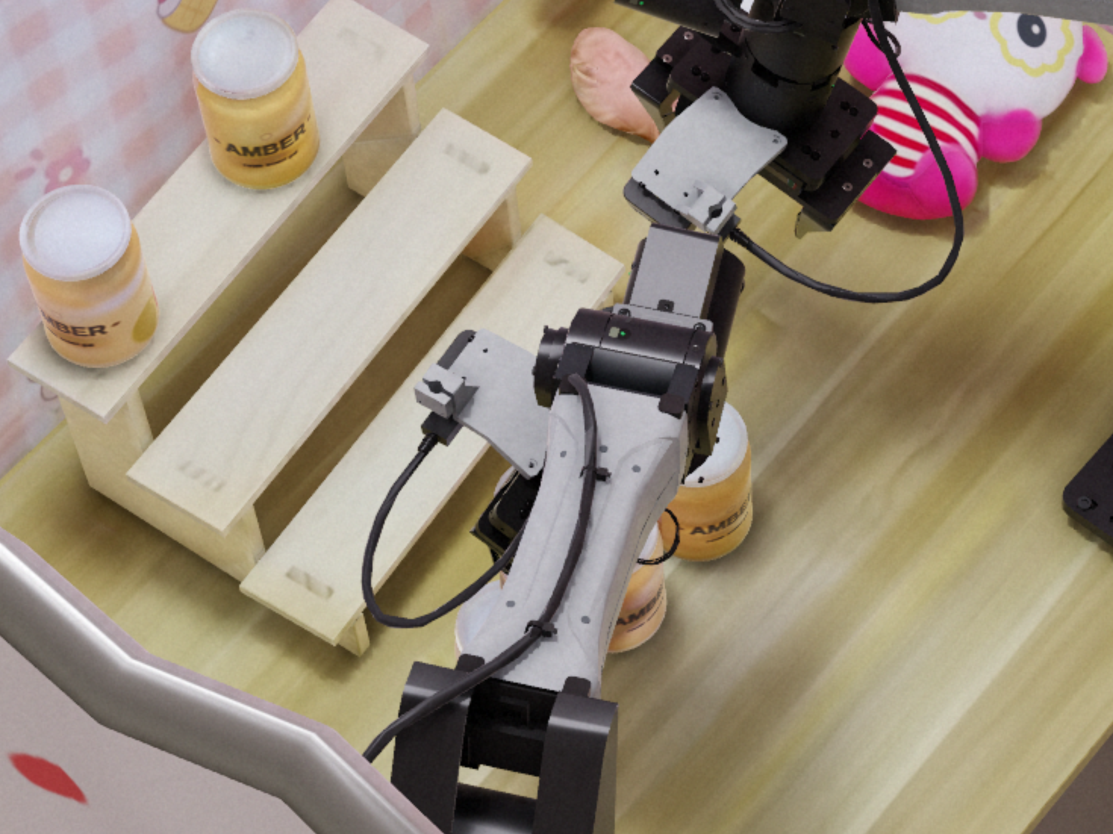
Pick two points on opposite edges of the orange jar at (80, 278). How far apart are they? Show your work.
True size ~ 6.3 cm
Opposite edges: (33, 294), (145, 257)
Apparent size = sqrt((145 - 33)**2 + (294 - 257)**2) = 118 px
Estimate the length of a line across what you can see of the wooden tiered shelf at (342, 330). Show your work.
True size ~ 30.7 cm
Opposite edges: (162, 531), (508, 145)
Apparent size = sqrt((508 - 162)**2 + (531 - 145)**2) = 518 px
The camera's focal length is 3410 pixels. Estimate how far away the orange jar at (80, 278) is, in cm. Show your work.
Depth = focal length * true size / apparent size = 3410 * 6.3 / 118 = 182.1 cm
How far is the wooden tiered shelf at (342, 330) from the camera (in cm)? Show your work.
Depth = focal length * true size / apparent size = 3410 * 30.7 / 518 = 202.1 cm
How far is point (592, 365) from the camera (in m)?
1.600
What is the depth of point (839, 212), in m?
1.859
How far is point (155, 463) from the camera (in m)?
1.933
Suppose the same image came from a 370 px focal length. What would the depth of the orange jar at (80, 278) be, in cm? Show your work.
Depth = focal length * true size / apparent size = 370 * 6.3 / 118 = 19.8 cm
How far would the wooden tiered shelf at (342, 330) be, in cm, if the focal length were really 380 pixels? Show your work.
Depth = focal length * true size / apparent size = 380 * 30.7 / 518 = 22.5 cm
